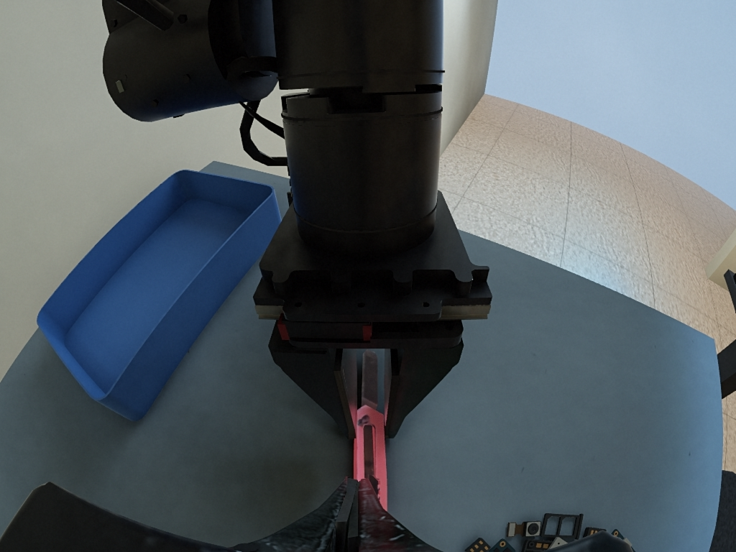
Distance (the pink utility knife at 365,466, the blue tray at 209,226) - 23.6 centimetres
distance from camera to the pink utility knife at 365,466 - 14.4 centimetres
camera-to-spot at 117,400 distance - 13.5 centimetres
farther of the spot at 387,134 and the spot at 309,246 - The spot at 309,246
viewer distance to the blue tray at 209,226 - 26.6 centimetres
